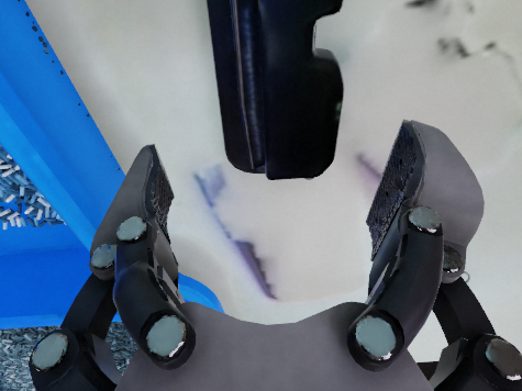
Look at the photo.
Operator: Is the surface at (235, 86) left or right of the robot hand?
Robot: left
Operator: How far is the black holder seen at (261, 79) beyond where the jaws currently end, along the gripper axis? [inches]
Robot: ~1.1 inches
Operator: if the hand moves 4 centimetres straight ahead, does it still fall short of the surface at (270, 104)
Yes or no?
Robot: no
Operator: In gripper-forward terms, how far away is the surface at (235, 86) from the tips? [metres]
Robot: ~0.027 metres
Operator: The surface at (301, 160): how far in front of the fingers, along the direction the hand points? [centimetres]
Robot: ~1.1 centimetres
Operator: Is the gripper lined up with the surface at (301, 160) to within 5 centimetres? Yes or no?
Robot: yes
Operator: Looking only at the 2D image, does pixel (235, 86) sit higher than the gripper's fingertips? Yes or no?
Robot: yes
